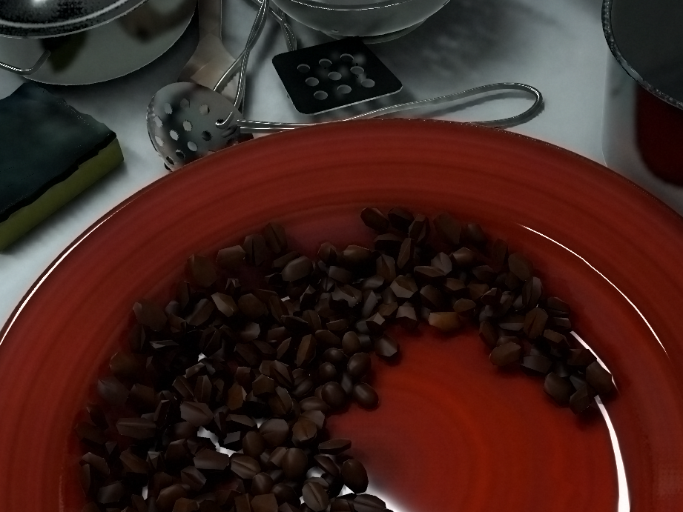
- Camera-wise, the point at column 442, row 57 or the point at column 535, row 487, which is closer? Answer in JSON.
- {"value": "point at column 535, row 487"}
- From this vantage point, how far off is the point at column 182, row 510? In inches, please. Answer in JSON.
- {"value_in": 16.1}
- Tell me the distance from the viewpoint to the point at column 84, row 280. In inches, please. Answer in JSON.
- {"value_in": 17.9}
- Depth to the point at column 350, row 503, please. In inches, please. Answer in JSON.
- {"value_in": 16.2}
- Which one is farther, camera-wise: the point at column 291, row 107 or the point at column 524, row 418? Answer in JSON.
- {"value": "point at column 291, row 107"}
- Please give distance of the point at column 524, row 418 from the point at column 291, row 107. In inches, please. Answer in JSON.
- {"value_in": 6.5}
